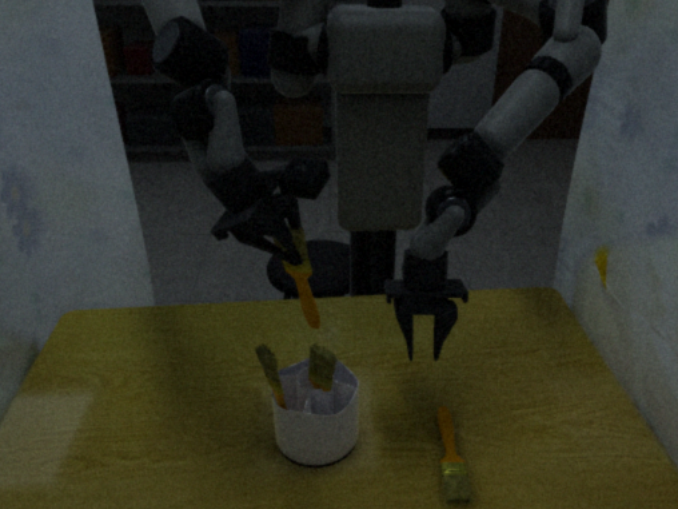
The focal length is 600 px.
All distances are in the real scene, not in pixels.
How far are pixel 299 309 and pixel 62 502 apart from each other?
0.526 m

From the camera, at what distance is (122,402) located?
96.3 centimetres

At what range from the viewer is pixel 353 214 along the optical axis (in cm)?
117.8

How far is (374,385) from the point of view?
987 mm

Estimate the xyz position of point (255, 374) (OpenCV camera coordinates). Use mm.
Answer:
(-140, 204, 1016)

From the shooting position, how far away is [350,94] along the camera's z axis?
106.5 cm

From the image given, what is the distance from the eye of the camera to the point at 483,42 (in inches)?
40.61

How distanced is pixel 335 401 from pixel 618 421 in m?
0.448

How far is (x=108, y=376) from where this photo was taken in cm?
101.9

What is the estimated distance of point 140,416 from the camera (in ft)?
3.073

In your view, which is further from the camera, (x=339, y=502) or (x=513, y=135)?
(x=339, y=502)

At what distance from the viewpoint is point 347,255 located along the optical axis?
1921 mm

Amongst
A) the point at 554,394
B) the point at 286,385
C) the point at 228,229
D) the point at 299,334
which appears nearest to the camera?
the point at 228,229

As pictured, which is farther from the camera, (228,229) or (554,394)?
(554,394)

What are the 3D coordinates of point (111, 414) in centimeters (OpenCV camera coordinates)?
(-35.2, 24.9, 94.1)

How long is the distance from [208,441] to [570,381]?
1.954ft

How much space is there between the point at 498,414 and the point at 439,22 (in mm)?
641

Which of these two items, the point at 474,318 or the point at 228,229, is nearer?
the point at 228,229

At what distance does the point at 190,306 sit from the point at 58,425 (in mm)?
340

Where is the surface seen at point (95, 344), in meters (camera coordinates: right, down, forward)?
(-0.436, 0.162, 1.096)

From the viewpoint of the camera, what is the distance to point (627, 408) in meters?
0.929

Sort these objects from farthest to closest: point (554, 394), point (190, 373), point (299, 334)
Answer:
point (299, 334) > point (190, 373) > point (554, 394)

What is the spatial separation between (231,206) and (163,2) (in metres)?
0.236
